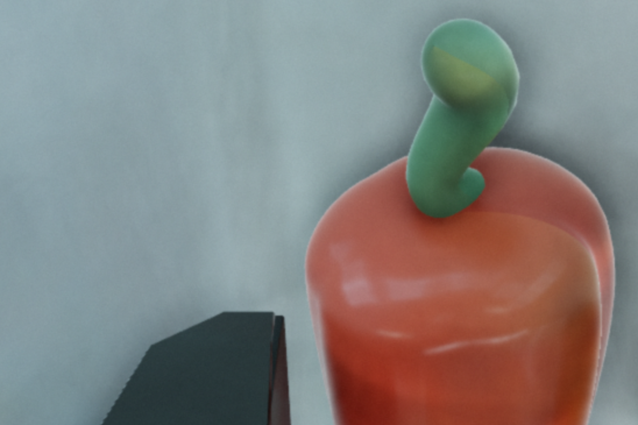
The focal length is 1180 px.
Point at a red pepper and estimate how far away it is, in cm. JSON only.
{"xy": [460, 235], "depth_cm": 9.9}
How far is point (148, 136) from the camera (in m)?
0.111
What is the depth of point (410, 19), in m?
0.113
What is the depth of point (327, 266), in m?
0.102
